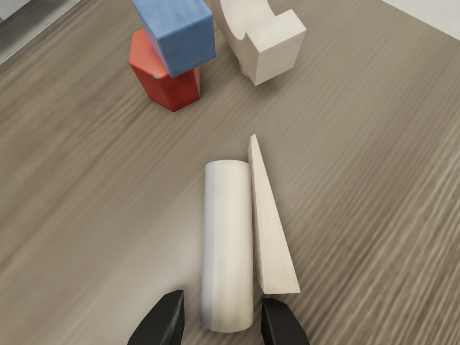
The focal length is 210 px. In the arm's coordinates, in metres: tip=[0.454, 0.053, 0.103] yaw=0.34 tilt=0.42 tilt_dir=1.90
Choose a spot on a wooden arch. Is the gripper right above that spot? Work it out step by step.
Wooden arch: at (266, 38)
Where the gripper would land: (223, 304)
Gap right in the image ≈ 0.022 m
Gap up in the image ≈ 0.144 m
Image right, in the arm's axes = (cos(yaw), sin(yaw)) = (cos(0.34), sin(0.34)) = (0.943, 0.333)
Image up, in the arm's axes = (-sin(yaw), cos(yaw)) = (-0.333, 0.943)
Move = gap right * image right + gap up * image up = 0.022 * (0.943, 0.333) + 0.144 * (-0.333, 0.943) = (-0.027, 0.143) m
New position = tip + move = (0.454, 0.053) + (-0.027, 0.143) = (0.427, 0.196) m
Distance to move = sqrt((-0.027)^2 + 0.143^2) = 0.146 m
Lined up (within 0.02 m)? 0.146 >= 0.02, so no
